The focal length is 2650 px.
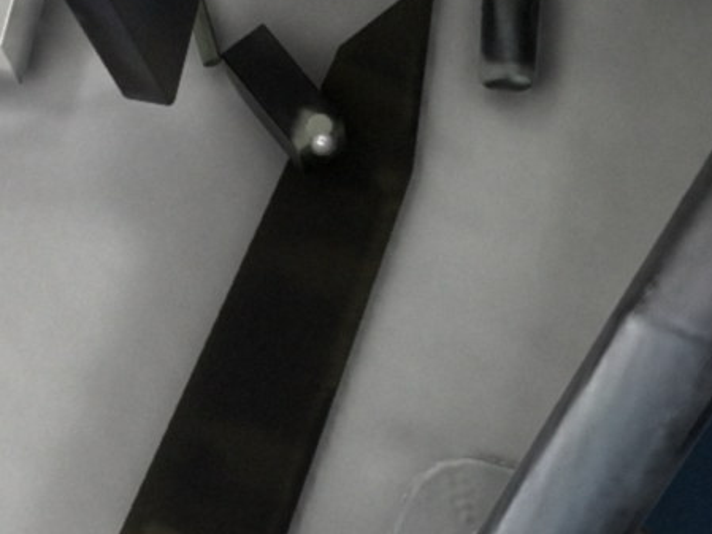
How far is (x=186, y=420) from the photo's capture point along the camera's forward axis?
2.493 feet

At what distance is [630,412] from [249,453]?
0.545 feet

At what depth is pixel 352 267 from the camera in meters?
0.770

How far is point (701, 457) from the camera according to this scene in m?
1.040

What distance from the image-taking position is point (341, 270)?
2.527ft

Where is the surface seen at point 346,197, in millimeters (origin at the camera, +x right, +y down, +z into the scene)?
(-3, -20, 777)

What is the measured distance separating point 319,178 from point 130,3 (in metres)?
0.214

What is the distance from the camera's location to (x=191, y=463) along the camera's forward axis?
0.756m

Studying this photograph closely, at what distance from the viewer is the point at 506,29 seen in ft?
2.539

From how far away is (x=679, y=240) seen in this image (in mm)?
605

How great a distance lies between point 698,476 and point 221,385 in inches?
12.95

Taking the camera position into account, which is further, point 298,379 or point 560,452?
point 298,379

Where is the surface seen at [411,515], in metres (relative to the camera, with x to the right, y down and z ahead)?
(0.016, 0.070, 0.742)

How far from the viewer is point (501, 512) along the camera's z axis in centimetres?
64.7

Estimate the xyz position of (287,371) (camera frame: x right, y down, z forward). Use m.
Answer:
(-0.020, 0.030, 0.762)

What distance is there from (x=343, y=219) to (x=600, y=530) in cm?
17.2

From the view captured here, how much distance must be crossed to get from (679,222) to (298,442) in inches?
7.25

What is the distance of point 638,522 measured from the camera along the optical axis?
2.099ft

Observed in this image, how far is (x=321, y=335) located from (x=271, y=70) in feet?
0.255
